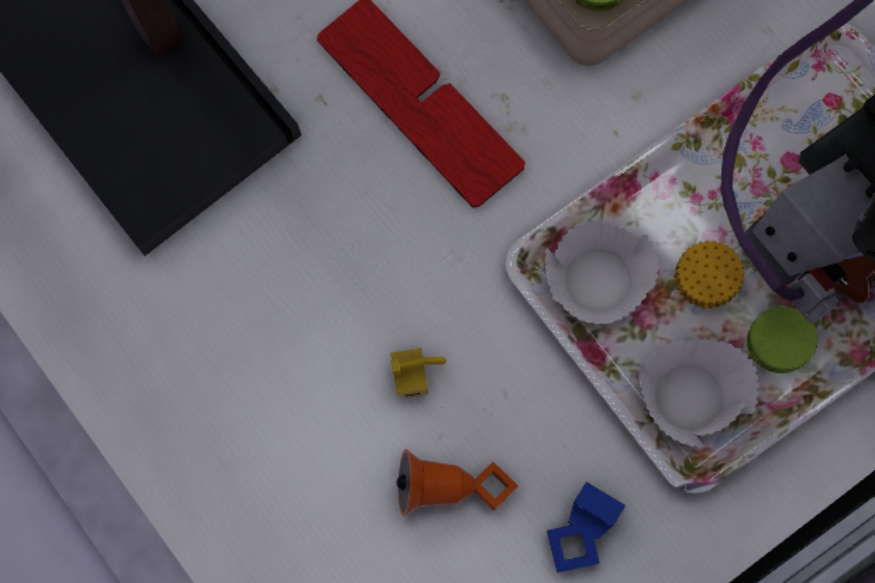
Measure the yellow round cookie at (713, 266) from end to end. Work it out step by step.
Actual size ≈ 4.7 cm
Endpoints: (690, 302), (728, 245)
Size in the image = √((728 - 690)² + (302 - 245)²) = 69 px
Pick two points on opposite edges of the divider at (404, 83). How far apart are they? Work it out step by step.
Actual size ≈ 18.1 cm
Endpoints: (341, 15), (501, 187)
Size in the image = √((501 - 341)² + (187 - 15)²) = 235 px
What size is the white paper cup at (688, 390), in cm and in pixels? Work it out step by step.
Actual size ≈ 7.4 cm
Endpoints: (652, 416), (745, 352)
Size in the image = √((745 - 652)² + (416 - 352)²) = 113 px
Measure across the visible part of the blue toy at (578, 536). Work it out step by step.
Actual size ≈ 6.2 cm
Endpoints: (557, 572), (605, 493)
Size in the image = √((605 - 557)² + (572 - 493)²) = 92 px
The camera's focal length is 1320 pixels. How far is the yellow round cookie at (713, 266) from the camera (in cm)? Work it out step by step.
Distance = focal length · actual size / size in the image = 1320 · 4.7 / 69 = 89.9 cm
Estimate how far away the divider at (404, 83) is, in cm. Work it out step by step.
Distance = focal length · actual size / size in the image = 1320 · 18.1 / 235 = 101.7 cm
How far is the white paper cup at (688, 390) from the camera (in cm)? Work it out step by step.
Distance = focal length · actual size / size in the image = 1320 · 7.4 / 113 = 86.4 cm
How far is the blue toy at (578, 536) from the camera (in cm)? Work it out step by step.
Distance = focal length · actual size / size in the image = 1320 · 6.2 / 92 = 89.0 cm
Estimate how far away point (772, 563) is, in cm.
91.6
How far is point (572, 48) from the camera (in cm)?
94.3
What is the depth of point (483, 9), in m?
0.976
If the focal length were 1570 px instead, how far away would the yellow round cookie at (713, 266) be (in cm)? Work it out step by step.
Distance = focal length · actual size / size in the image = 1570 · 4.7 / 69 = 106.9 cm
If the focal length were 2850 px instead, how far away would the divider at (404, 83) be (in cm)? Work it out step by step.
Distance = focal length · actual size / size in the image = 2850 · 18.1 / 235 = 219.5 cm
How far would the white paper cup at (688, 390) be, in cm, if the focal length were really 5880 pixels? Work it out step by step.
Distance = focal length · actual size / size in the image = 5880 · 7.4 / 113 = 385.1 cm
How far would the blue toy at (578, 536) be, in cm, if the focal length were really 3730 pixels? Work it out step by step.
Distance = focal length · actual size / size in the image = 3730 · 6.2 / 92 = 251.4 cm
